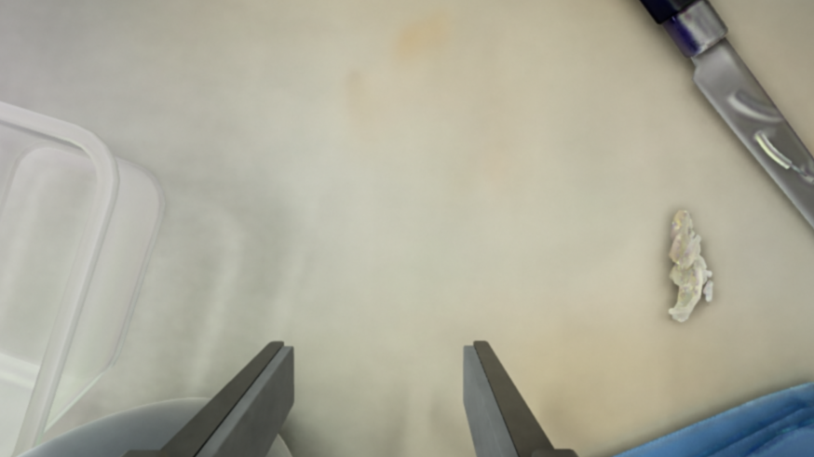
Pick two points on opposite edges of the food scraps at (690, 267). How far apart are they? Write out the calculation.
True size ≈ 4.9 cm
Endpoints: (690, 218), (690, 312)
Apparent size = 312 - 218 = 94 px
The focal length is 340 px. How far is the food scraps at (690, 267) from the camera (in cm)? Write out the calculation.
Distance = focal length · true size / apparent size = 340 · 4.9 / 94 = 17.7 cm
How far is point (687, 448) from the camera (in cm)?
17.7
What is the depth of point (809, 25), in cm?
18.5
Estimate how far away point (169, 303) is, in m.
0.19
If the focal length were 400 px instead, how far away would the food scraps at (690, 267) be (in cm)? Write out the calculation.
Distance = focal length · true size / apparent size = 400 · 4.9 / 94 = 20.9 cm
